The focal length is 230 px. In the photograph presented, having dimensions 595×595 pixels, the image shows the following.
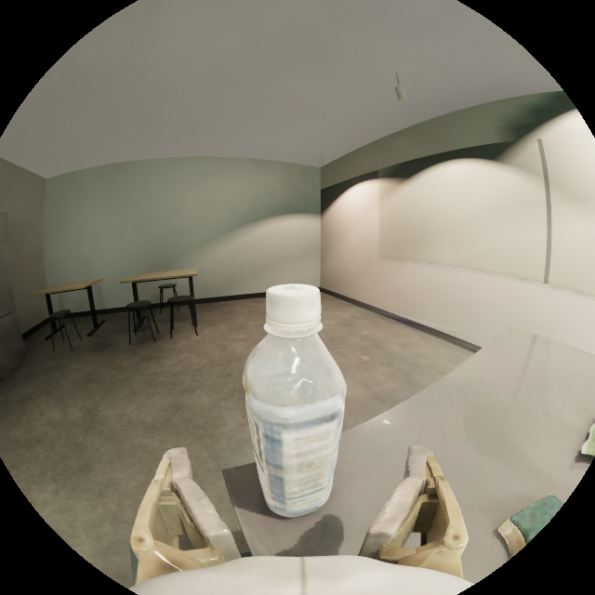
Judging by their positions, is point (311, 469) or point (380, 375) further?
point (380, 375)

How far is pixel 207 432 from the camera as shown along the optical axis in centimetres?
119.3

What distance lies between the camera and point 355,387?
1711mm

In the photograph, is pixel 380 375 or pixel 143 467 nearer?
pixel 143 467

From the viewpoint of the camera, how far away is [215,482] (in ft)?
2.76

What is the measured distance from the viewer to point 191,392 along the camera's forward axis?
5.184 feet

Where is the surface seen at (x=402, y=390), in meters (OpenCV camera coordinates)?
(0.829, 0.733, 1.616)

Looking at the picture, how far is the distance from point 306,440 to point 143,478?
4.384 ft

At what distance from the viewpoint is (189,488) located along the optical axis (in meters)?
0.06

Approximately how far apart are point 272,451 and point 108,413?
1871 mm

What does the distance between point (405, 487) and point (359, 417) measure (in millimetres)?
1527

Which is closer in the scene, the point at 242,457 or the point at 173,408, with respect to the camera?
the point at 242,457

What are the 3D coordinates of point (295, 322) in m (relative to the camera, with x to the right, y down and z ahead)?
(-0.001, 0.012, 0.114)

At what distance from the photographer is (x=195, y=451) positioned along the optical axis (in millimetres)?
1030

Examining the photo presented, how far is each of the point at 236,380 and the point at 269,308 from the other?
6.167 ft

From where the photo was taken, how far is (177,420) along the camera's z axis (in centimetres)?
125.3

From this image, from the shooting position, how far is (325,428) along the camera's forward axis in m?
0.12
